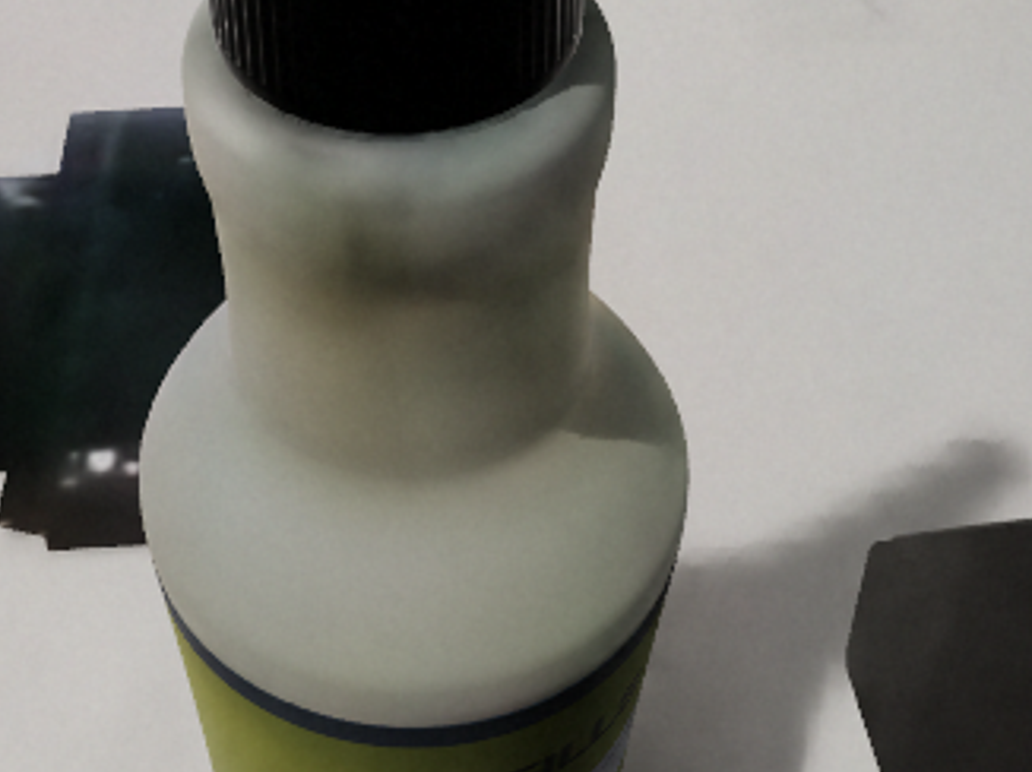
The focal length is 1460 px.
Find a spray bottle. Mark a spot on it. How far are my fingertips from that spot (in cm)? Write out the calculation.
Where the fingertips would meet: pixel (332, 597), depth ≈ 10.3 cm
Spray bottle: pixel (492, 441), depth ≈ 15.4 cm
Ahead = object depth − fingertip depth = 15.4 − 10.3 = 5.1 cm
Right of the fingertips ≈ 1.4 cm
Down from the fingertips ≈ -1.0 cm
Total distance = √(ahead² + right² + down²) = √(5.1² + 1.4² + (-1.0)²) = 5.4 cm
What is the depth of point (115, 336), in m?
0.361
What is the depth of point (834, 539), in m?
0.322
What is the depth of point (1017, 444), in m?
0.339
